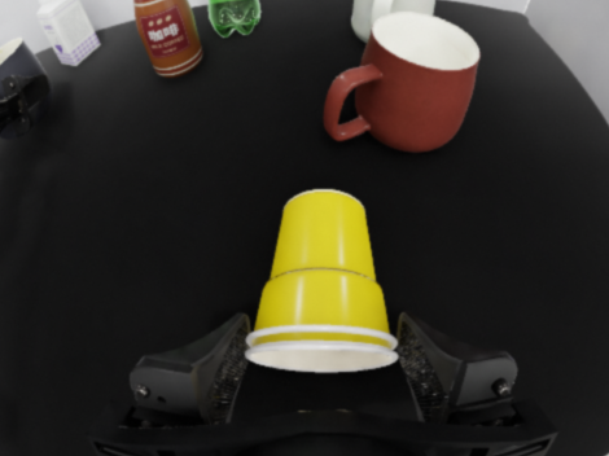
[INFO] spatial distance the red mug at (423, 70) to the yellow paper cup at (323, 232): 12cm
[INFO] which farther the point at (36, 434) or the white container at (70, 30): the white container at (70, 30)
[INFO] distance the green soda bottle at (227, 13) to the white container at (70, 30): 24cm
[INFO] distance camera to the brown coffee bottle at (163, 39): 25cm
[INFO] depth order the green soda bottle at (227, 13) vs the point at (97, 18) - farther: the point at (97, 18)
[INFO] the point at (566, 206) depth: 22cm
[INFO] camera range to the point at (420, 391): 12cm
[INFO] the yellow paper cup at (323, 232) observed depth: 16cm
